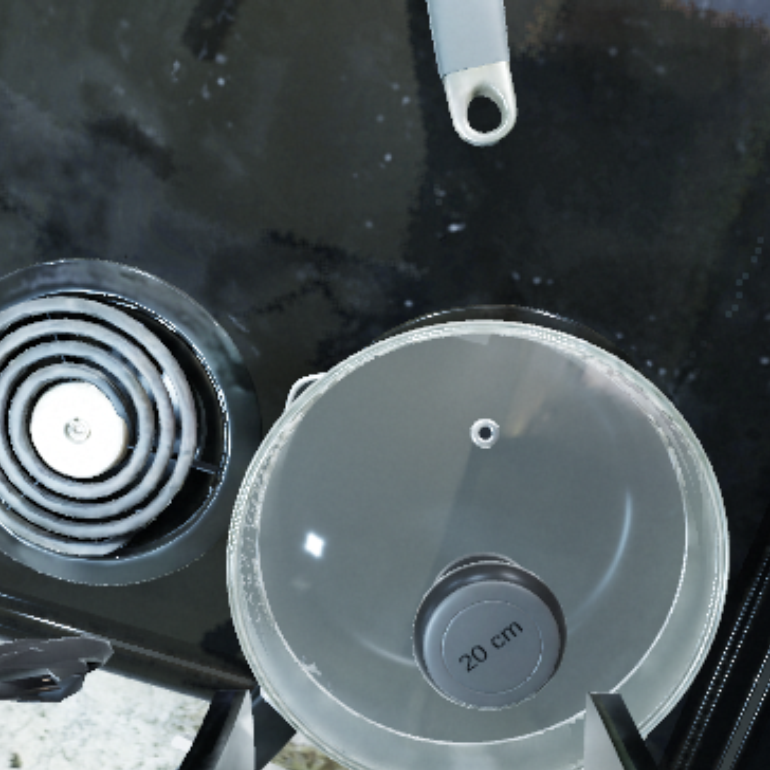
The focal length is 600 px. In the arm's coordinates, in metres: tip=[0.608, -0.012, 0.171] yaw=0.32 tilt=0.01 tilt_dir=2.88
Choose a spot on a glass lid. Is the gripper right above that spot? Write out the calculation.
Glass lid: pixel (529, 455)
Spot straight below the gripper: (415, 567)
Gap right in the picture ~ 0.042 m
Gap up in the picture ~ 0.042 m
Picture right, in the arm's axes = (cos(yaw), sin(yaw)) = (cos(0.32), sin(0.32)) = (0.949, 0.315)
Picture up, in the arm's axes = (-sin(yaw), cos(yaw)) = (-0.315, 0.949)
Move = gap right * picture right + gap up * picture up = 0.042 * (0.949, 0.315) + 0.042 * (-0.315, 0.949) = (0.027, 0.053) m
Target = tip + move = (0.608, -0.012) + (0.027, 0.053) = (0.635, 0.041) m
Length of the move = sqrt(0.027**2 + 0.053**2) = 0.059 m
Lined up (within 0.02 m)? 0.059 >= 0.02, so no
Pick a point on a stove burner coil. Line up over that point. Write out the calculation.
Stove burner coil: pixel (85, 428)
Spot straight below the gripper: (415, 567)
Gap right in the picture ~ -0.186 m
Gap up in the picture ~ 0.031 m
Picture right, in the arm's axes = (cos(yaw), sin(yaw)) = (cos(0.32), sin(0.32)) = (0.949, 0.315)
Picture up, in the arm's axes = (-sin(yaw), cos(yaw)) = (-0.315, 0.949)
Move = gap right * picture right + gap up * picture up = -0.186 * (0.949, 0.315) + 0.031 * (-0.315, 0.949) = (-0.186, -0.029) m
Target = tip + move = (0.608, -0.012) + (-0.186, -0.029) = (0.422, -0.041) m
Length of the move = sqrt((-0.186)**2 + (-0.029)**2) = 0.188 m
Lined up before the move (within 0.02 m)? 0.188 >= 0.02, so no
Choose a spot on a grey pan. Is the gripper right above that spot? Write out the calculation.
Grey pan: pixel (466, 72)
Spot straight below the gripper: (415, 567)
Gap right in the picture ~ 0.019 m
Gap up in the picture ~ 0.187 m
Picture right, in the arm's axes = (cos(yaw), sin(yaw)) = (cos(0.32), sin(0.32)) = (0.949, 0.315)
Picture up, in the arm's axes = (-sin(yaw), cos(yaw)) = (-0.315, 0.949)
Move = gap right * picture right + gap up * picture up = 0.019 * (0.949, 0.315) + 0.187 * (-0.315, 0.949) = (-0.041, 0.183) m
Target = tip + move = (0.608, -0.012) + (-0.041, 0.183) = (0.567, 0.171) m
Length of the move = sqrt((-0.041)**2 + 0.183**2) = 0.188 m
Lined up (within 0.02 m)? 0.188 >= 0.02, so no
